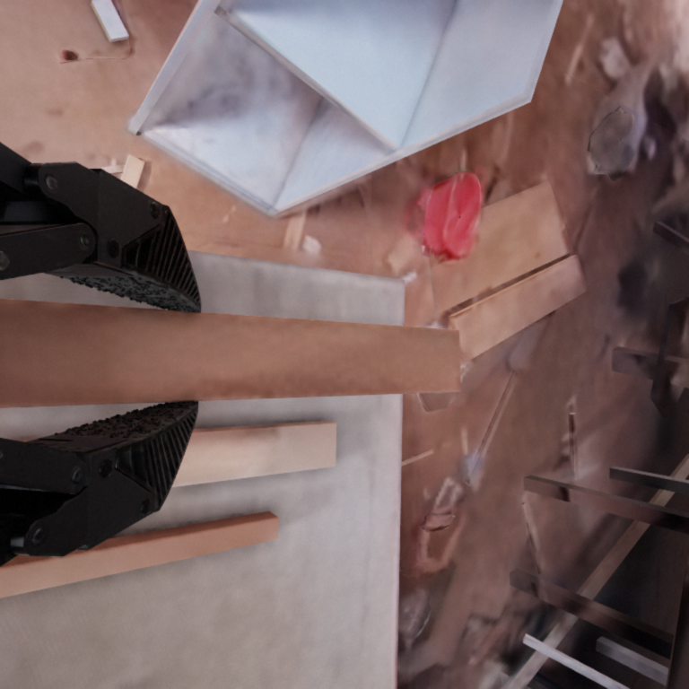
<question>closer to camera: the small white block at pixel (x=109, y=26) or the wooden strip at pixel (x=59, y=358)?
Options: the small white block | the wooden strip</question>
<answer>the wooden strip</answer>
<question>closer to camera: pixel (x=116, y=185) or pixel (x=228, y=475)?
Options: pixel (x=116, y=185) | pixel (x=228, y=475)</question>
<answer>pixel (x=116, y=185)</answer>
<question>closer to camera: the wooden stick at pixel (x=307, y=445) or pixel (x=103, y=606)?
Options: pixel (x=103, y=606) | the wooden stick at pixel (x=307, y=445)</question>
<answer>pixel (x=103, y=606)</answer>
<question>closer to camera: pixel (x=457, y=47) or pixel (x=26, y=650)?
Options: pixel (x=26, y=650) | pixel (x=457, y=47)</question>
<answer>pixel (x=26, y=650)</answer>
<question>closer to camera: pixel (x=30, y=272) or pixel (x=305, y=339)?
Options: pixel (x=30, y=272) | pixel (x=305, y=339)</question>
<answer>pixel (x=30, y=272)</answer>
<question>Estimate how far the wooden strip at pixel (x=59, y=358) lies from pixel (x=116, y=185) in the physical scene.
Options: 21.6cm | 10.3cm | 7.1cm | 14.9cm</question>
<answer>7.1cm</answer>
